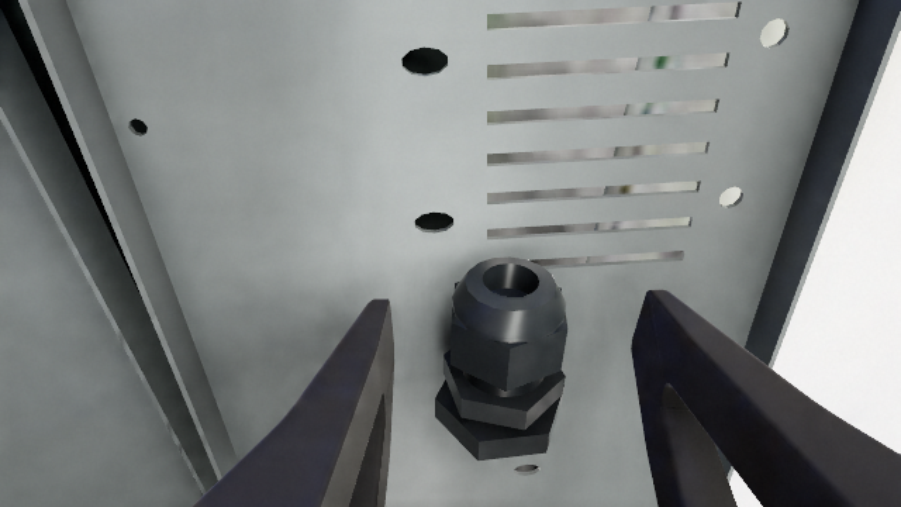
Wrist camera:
* **forward fingertip travel left to the point at (860, 121):** 10mm
* **forward reach from the jaw tips to the point at (859, 59):** 15mm
* **the point at (859, 59) side relative to gripper (left/right):** right
* **camera depth of the point at (17, 378):** 124mm
